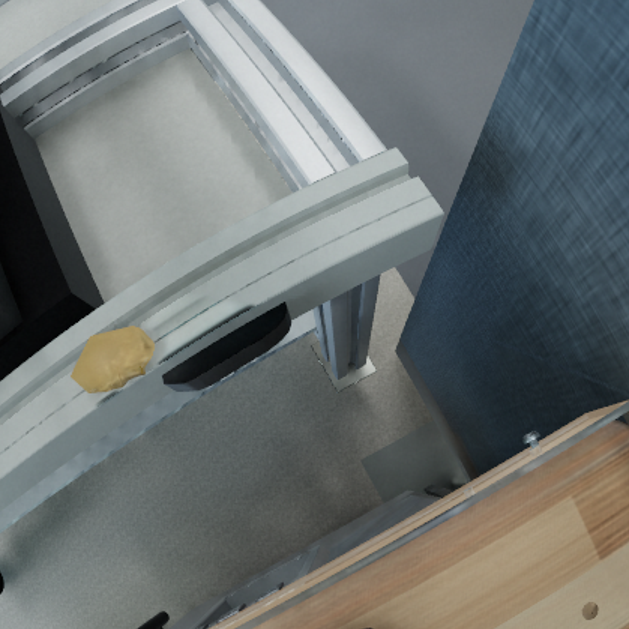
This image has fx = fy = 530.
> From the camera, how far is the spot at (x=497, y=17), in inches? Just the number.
36.1
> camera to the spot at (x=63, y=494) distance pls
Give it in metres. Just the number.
0.692
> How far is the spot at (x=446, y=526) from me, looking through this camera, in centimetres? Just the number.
17.5
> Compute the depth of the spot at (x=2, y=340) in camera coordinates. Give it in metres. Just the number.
0.217
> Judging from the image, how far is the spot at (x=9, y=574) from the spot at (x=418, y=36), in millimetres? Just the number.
1125
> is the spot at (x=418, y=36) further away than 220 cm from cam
no
